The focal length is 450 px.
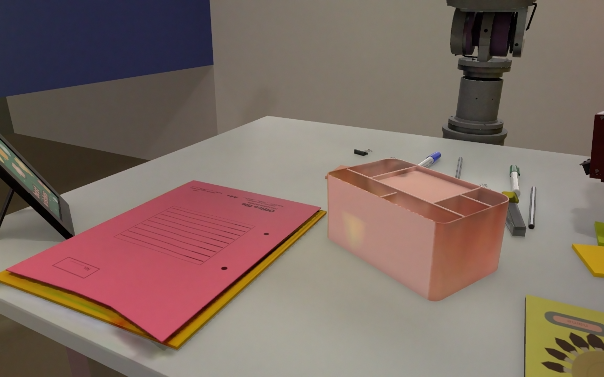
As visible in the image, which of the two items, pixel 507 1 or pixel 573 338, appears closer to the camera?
pixel 573 338

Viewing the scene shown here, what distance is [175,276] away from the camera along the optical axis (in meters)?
0.518

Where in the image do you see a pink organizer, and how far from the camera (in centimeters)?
(420, 225), 48.4 centimeters

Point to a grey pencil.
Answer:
[532,190]

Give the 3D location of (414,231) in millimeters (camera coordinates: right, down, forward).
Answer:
(122, 47, 494)

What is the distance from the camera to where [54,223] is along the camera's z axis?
1.974 feet

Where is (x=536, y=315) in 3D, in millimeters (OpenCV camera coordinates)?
(241, 130, 466)

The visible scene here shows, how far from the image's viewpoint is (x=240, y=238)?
0.606m

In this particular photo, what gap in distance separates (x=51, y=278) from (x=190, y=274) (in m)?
0.155

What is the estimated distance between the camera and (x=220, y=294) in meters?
0.498

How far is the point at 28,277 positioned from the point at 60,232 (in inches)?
4.05

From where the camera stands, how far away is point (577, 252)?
0.597 metres

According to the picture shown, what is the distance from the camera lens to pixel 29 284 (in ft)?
1.683

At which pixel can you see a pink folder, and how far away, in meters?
[161, 274], 0.521 meters

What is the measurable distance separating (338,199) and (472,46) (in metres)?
0.744

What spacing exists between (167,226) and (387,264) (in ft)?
1.012

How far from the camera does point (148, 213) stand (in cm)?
67.7

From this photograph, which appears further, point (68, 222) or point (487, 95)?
point (487, 95)

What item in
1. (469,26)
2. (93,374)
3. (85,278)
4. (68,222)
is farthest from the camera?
(469,26)

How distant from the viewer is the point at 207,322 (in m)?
0.460
